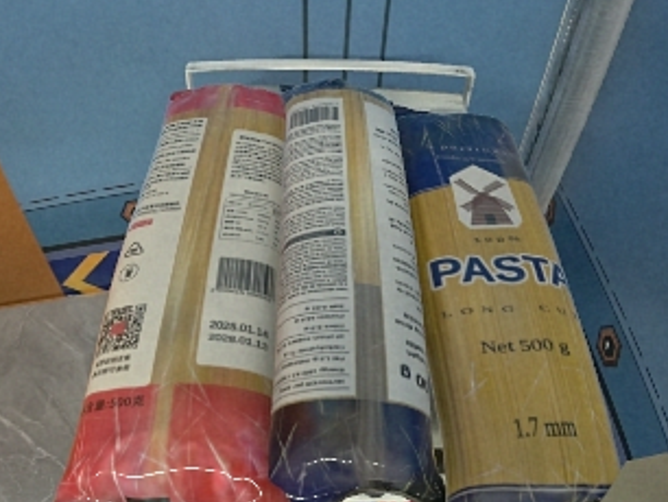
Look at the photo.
From the white shelf seen at x=402, y=99 to the pasta bag seen at x=195, y=330 it is 26 cm.
Of the spot at pixel x=221, y=3 and the pasta bag seen at x=195, y=330, the one in front from the camera's view is the pasta bag seen at x=195, y=330.
The real-world distance between the spot at pixel x=337, y=468 and the spot at pixel x=221, y=3 is approximately 42 cm.
The white shelf seen at x=402, y=99 has a depth from the camera of 41 cm.
The z-distance from the camera to the spot at pixel x=337, y=217 is 26 cm.
The spot at pixel x=284, y=127 is at a depth of 34 cm.
